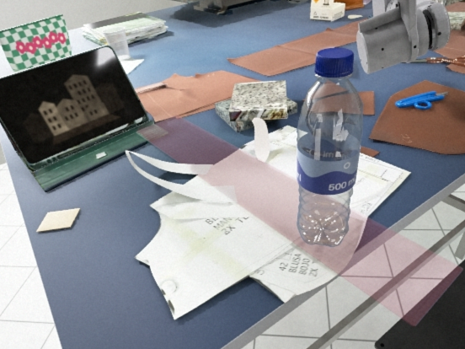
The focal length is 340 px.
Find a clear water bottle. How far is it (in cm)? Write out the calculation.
Location: (328, 174)
Edge pixels: (296, 158), (358, 160)
Size in pixels = √((358 − 296)² + (160 − 158)²) = 62 px
True size ≈ 6.1 cm
Distance = focal length × true size ÷ size in pixels = 340 × 6.1 ÷ 62 = 33.5 cm
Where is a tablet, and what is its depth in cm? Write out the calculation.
Location: (64, 99)
Edge pixels: (9, 140), (130, 81)
Size in pixels = √((130 − 9)² + (140 − 81)²) = 135 px
True size ≈ 25.2 cm
Distance = focal length × true size ÷ size in pixels = 340 × 25.2 ÷ 135 = 63.5 cm
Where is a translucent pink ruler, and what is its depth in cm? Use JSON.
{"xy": [422, 275], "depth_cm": 36.8}
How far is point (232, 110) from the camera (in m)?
0.656
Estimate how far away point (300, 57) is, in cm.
97.7
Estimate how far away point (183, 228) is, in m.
0.466
